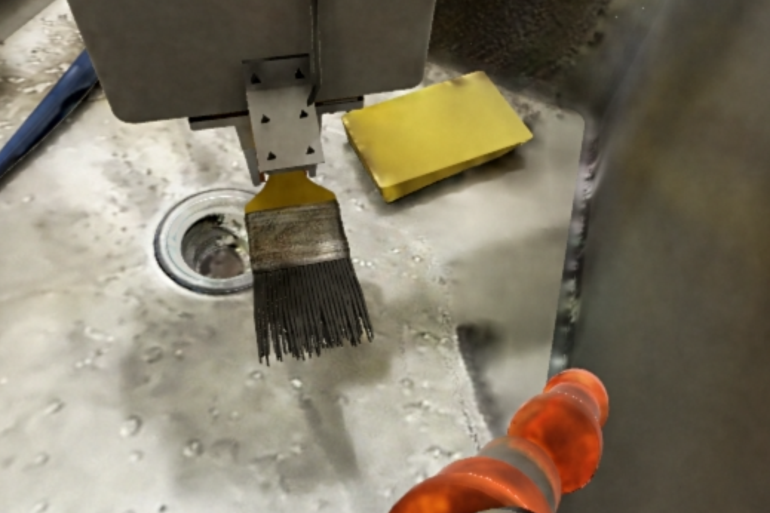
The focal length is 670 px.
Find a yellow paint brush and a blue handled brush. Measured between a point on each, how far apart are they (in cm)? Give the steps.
Yellow paint brush: at (285, 249), depth ~ 31.3 cm
Blue handled brush: at (3, 162), depth ~ 43.4 cm
Gap in the image plane ~ 21.7 cm
Depth gap = 43.4 - 31.3 = 12.1 cm
Total distance = sqrt(gap in the image plane**2 + depth gap**2) = sqrt(21.7**2 + 12.1**2) = 24.8 cm
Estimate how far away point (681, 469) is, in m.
0.233
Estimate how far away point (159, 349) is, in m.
0.394
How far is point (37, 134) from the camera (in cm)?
45.3
